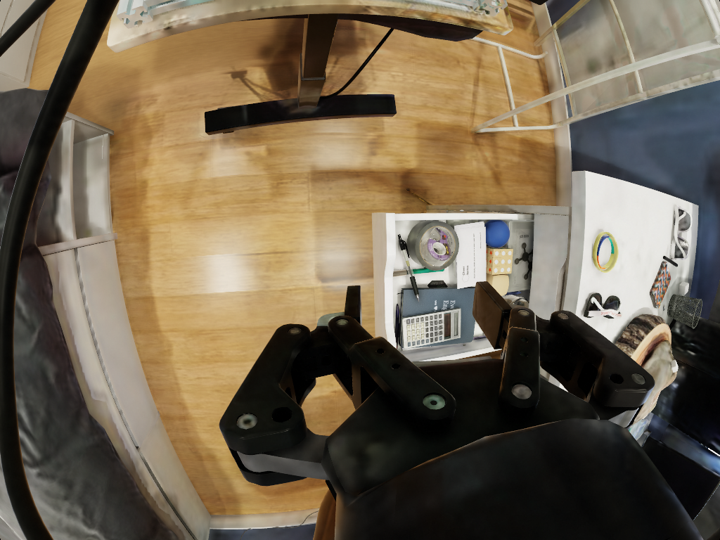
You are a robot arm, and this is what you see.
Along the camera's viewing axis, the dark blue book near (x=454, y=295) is 0.65m out.
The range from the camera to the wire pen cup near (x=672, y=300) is 0.57m.
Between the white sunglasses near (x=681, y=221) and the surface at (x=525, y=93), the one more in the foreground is the white sunglasses near (x=681, y=221).
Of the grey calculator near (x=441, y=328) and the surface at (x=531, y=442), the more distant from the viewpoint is the grey calculator near (x=441, y=328).
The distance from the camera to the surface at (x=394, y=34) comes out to 0.99m.
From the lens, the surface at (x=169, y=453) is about 1.04m away.
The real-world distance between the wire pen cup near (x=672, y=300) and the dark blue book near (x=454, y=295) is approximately 0.71m.
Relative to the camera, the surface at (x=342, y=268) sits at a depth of 1.13m.
